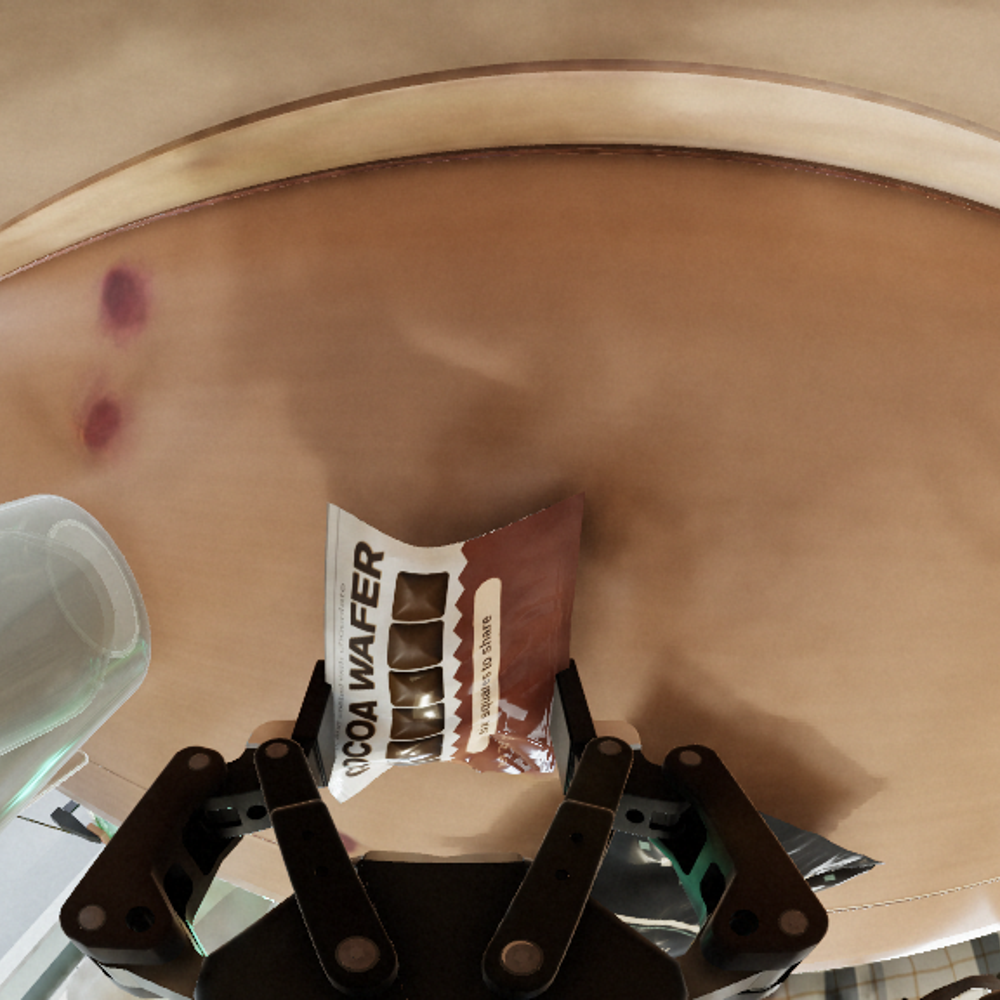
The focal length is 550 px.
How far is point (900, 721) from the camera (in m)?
0.14
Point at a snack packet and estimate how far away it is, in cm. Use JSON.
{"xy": [438, 665], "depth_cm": 12.9}
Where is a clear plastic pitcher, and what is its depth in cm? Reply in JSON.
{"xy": [33, 605], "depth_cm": 15.2}
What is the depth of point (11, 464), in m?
0.23
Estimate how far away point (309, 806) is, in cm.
9.4
